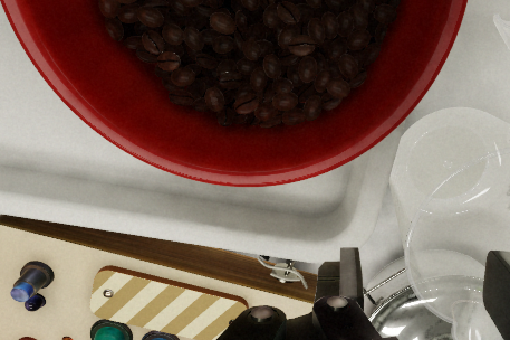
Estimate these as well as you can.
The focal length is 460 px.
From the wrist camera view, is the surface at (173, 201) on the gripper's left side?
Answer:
Yes
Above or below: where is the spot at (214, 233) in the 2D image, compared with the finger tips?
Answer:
In the 2D image, the spot at (214, 233) is above the finger tips.
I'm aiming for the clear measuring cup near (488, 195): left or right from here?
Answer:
From what I can see, right.
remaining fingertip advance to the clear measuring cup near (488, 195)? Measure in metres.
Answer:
About 0.100 metres.
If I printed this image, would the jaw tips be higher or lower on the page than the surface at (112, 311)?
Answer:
The jaw tips are higher in the image.
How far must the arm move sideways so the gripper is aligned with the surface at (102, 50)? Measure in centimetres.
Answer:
Probably 12.5 centimetres to the left.
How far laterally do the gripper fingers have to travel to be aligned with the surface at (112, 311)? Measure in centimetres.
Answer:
Roughly 15.0 centimetres to the left for the surface at (112, 311).
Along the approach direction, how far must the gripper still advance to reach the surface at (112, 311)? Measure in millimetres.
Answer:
About 65 millimetres, forward only.
